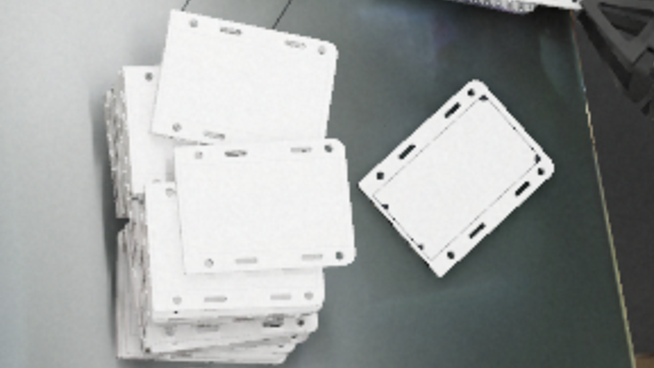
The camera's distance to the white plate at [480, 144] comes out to 3.43 meters.
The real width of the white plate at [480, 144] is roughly 0.14 meters.
